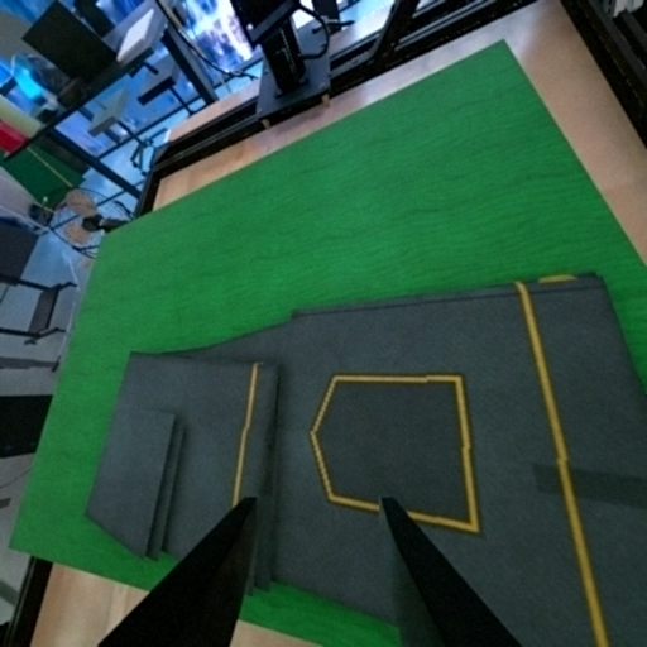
Prompt: distance from camera to the point at (32, 475)?
Response: approximately 22.1 centimeters

Prompt: From the camera, how far is the point at (258, 272)?
Response: approximately 18.6 centimeters

Prompt: Work out how far the point at (277, 283) is from the camera's viewpoint.
Response: approximately 17.6 centimeters

Prompt: Say whether the point at (359, 196) is located less than 40 centimeters from the camera that shot this.
Response: yes

Prompt: Tell me if the point at (618, 393) is farther away than the point at (437, 273).
Response: no

